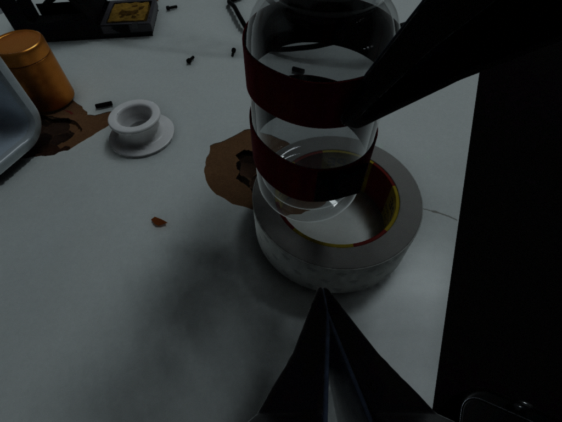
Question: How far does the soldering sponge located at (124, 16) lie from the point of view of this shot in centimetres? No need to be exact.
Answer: The depth is 42 cm.

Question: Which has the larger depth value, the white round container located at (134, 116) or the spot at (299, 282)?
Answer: The white round container located at (134, 116) is farther.

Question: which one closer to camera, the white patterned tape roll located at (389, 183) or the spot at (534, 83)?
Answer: The white patterned tape roll located at (389, 183).

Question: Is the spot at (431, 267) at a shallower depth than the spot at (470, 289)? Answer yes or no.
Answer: Yes

